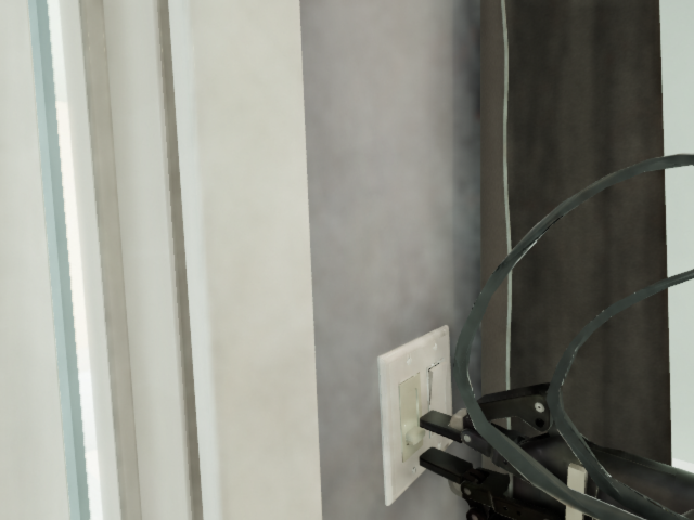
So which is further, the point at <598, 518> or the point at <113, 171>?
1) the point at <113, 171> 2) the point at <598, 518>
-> 1
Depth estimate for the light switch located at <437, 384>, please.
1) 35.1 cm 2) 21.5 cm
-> 1
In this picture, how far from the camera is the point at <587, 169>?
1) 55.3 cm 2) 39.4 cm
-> 2
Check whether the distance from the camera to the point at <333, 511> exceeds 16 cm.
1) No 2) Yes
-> 2
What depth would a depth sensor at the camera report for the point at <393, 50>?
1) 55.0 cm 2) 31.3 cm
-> 2
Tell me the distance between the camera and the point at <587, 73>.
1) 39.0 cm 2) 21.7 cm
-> 1
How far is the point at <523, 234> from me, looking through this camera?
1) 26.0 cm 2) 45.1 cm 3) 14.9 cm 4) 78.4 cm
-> 2
